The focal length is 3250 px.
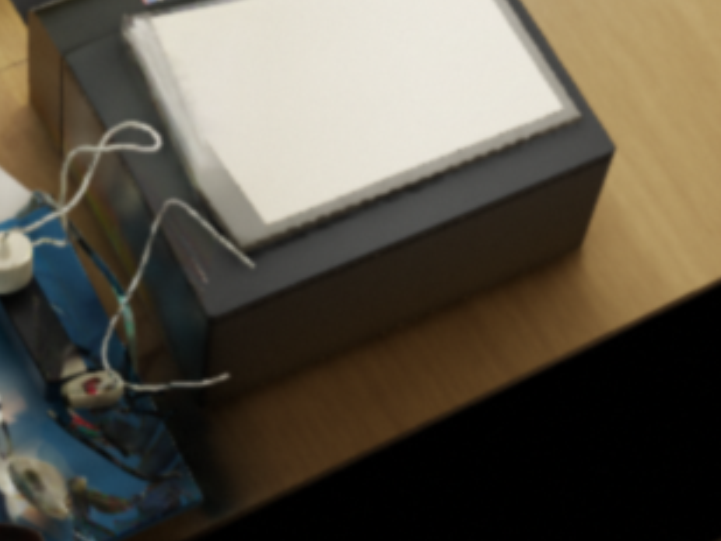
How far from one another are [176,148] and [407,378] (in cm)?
30.3

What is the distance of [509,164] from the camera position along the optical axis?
8.949 feet

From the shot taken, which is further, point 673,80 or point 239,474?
point 673,80

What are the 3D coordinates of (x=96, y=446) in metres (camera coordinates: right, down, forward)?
(-0.217, 0.145, 2.673)

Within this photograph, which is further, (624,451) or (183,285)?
(624,451)

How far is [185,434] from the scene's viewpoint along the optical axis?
277.5 centimetres

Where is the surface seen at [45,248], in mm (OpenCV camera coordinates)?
(-272, -19, 2808)

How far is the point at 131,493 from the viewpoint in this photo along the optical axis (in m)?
2.702

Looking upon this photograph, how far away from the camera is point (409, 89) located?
2739 mm

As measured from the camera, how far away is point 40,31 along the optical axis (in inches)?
109.02

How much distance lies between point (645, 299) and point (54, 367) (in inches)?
21.18

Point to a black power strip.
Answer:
(52, 341)

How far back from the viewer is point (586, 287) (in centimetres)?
288.0

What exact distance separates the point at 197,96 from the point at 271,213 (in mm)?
123

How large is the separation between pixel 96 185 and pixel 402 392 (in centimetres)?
32.0

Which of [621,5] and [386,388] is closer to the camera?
[386,388]

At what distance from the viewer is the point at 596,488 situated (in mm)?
3249

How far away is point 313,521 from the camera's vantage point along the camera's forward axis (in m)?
2.896
